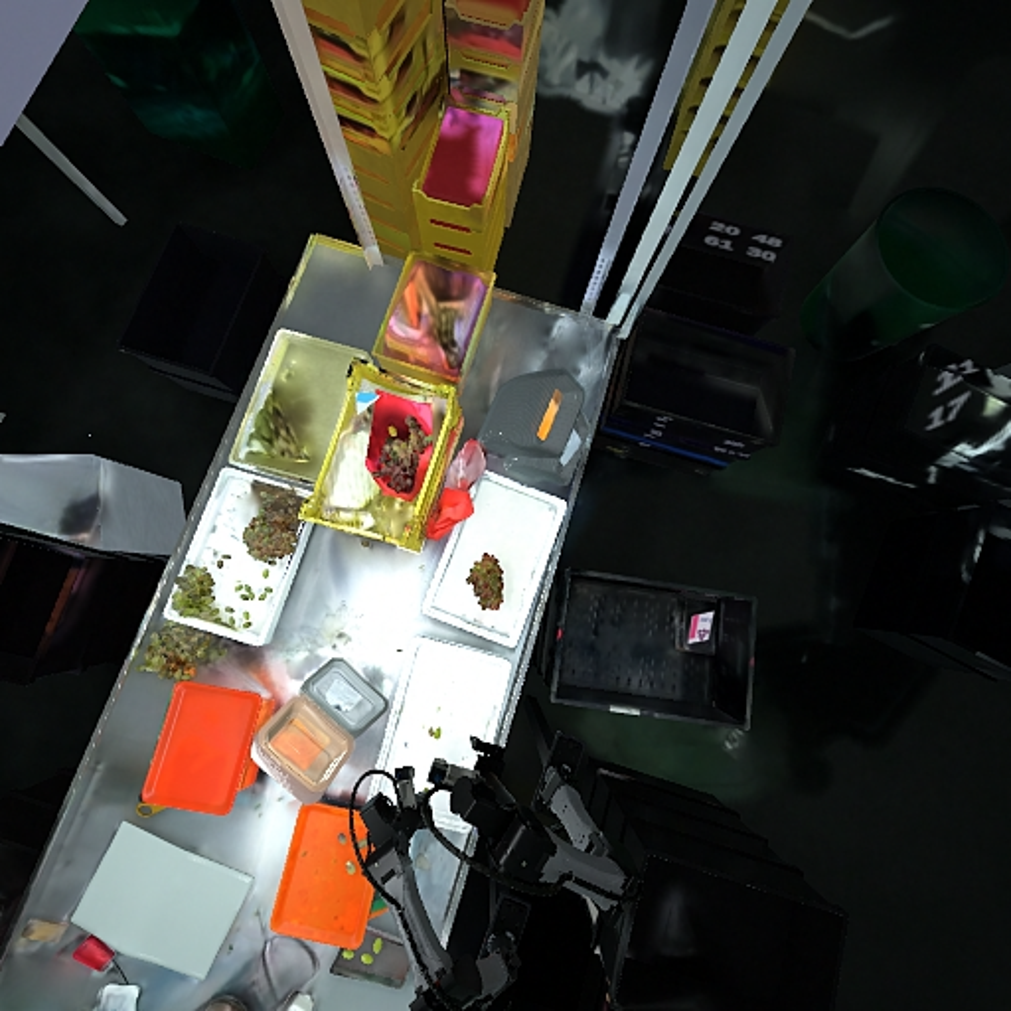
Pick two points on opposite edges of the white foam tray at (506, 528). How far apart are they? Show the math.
True span: about 46.0 cm
Edges: (467, 629), (523, 486)
Span in the image = sqrt((523 - 467)^2 + (629 - 486)^2) = 154 px
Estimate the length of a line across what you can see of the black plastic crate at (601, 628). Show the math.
True span: about 61.9 cm
Edges: (553, 634), (753, 662)
Span in the image = sqrt((753 - 553)^2 + (662 - 634)^2) = 202 px
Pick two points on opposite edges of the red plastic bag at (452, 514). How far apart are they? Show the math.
True span: about 14.8 cm
Edges: (442, 537), (462, 492)
Span in the image = sqrt((462 - 442)^2 + (537 - 492)^2) = 49 px
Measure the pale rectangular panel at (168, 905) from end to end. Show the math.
True span: about 39.0 cm
Edges: (96, 869), (226, 934)
Span in the image = sqrt((226 - 96)^2 + (934 - 869)^2) = 145 px
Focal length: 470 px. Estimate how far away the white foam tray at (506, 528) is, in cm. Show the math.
Distance = focal length * true span / span in the image = 470 * 46.0 / 154 = 140.4 cm
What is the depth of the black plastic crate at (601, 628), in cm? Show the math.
Distance = focal length * true span / span in the image = 470 * 61.9 / 202 = 144.0 cm
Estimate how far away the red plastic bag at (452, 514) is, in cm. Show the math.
Distance = focal length * true span / span in the image = 470 * 14.8 / 49 = 142.0 cm
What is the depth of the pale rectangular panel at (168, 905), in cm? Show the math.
Distance = focal length * true span / span in the image = 470 * 39.0 / 145 = 126.4 cm
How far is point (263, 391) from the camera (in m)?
1.443
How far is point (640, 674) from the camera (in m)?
1.578
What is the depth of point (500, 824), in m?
0.777
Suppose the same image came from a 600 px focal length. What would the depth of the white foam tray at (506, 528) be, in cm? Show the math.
Distance = focal length * true span / span in the image = 600 * 46.0 / 154 = 179.2 cm
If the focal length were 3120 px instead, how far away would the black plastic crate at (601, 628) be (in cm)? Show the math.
Distance = focal length * true span / span in the image = 3120 * 61.9 / 202 = 956.1 cm
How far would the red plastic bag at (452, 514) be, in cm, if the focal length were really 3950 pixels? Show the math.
Distance = focal length * true span / span in the image = 3950 * 14.8 / 49 = 1193.1 cm
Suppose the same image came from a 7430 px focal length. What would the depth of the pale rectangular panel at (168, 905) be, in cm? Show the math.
Distance = focal length * true span / span in the image = 7430 * 39.0 / 145 = 1998.4 cm
